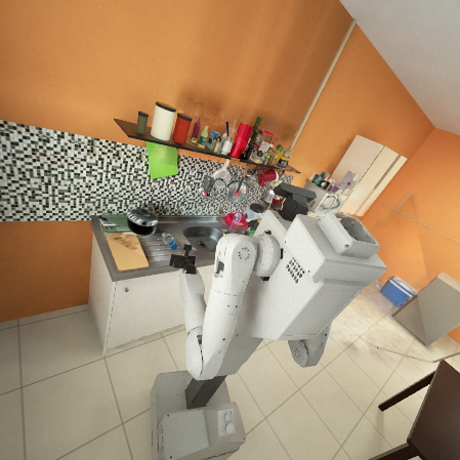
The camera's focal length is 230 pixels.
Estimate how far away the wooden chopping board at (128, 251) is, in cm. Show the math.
Physical size: about 20.4 cm
Endpoints: (112, 258), (142, 247)
Size in the image = sqrt((142 - 112)^2 + (258 - 247)^2) = 32 px
Distance from the camera = focal length * physical size / size in the image = 230 * 20.4 / 32 = 146.6 cm
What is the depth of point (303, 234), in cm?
63.5
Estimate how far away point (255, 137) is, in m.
1.589
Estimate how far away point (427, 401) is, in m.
1.509
